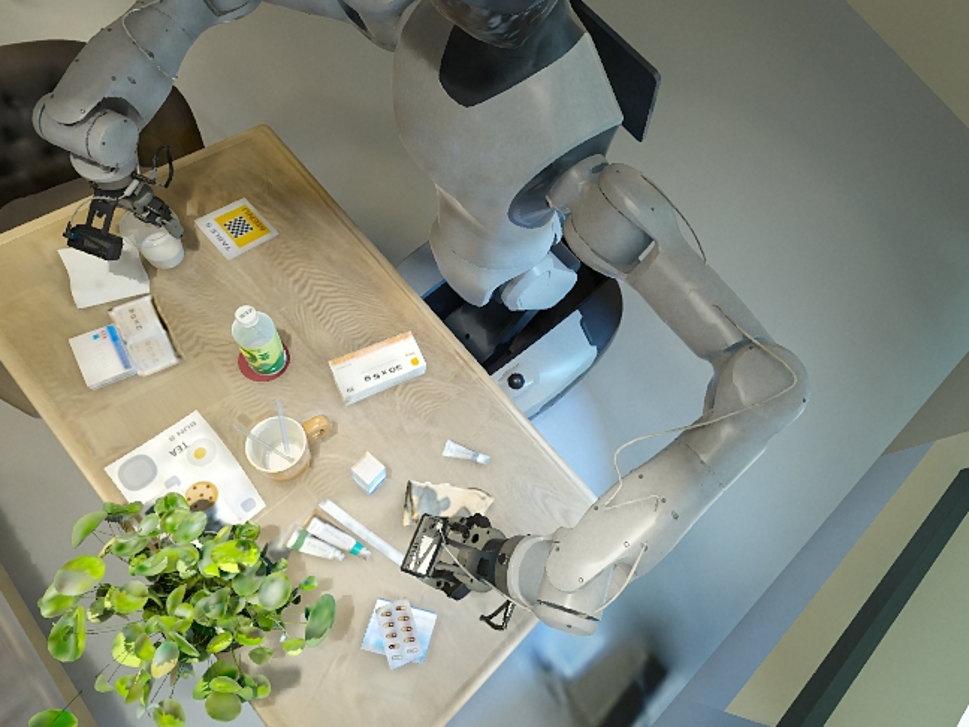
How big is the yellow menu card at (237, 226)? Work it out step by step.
Physical size ~ 10.9 cm
Edge pixels: (211, 240), (261, 215)
Apparent size = sqrt((261 - 211)**2 + (240 - 215)**2) = 56 px
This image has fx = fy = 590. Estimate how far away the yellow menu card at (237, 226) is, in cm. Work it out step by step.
Depth = focal length * physical size / apparent size = 590 * 10.9 / 56 = 114.8 cm
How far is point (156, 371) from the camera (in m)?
1.059
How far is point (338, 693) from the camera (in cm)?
93.9
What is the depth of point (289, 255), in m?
1.222
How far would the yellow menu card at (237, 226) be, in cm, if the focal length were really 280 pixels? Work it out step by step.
Depth = focal length * physical size / apparent size = 280 * 10.9 / 56 = 54.5 cm
